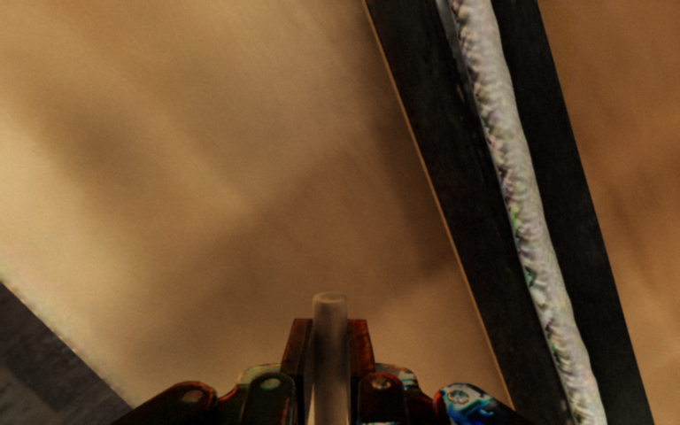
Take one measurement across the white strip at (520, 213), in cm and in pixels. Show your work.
Real span ≈ 1.5 cm
Edge pixels: (508, 217), (542, 208)
Span in pixels = √((542 − 508)² + (217 − 208)²) = 35 px
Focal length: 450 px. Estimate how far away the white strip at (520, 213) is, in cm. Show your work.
Distance = focal length × real span ÷ span in pixels = 450 × 1.5 ÷ 35 = 19.3 cm
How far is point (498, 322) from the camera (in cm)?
21.7
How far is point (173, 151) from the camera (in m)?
0.247
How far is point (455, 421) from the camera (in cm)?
10.2
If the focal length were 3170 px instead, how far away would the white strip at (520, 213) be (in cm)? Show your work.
Distance = focal length × real span ÷ span in pixels = 3170 × 1.5 ÷ 35 = 135.9 cm
